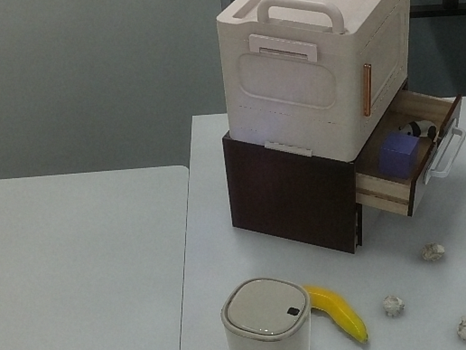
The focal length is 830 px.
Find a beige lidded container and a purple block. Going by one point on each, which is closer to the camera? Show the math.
Beige lidded container: pixel (274, 326), depth ≈ 125.0 cm
Purple block: pixel (397, 160), depth ≈ 154.1 cm
Depths: 125.0 < 154.1
Closer to the camera: beige lidded container
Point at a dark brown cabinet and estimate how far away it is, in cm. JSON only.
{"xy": [329, 196], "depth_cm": 152.2}
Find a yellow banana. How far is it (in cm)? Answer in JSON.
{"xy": [349, 317], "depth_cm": 141.0}
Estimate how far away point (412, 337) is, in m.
1.417
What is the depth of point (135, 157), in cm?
247.2
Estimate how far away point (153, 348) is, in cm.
141.6
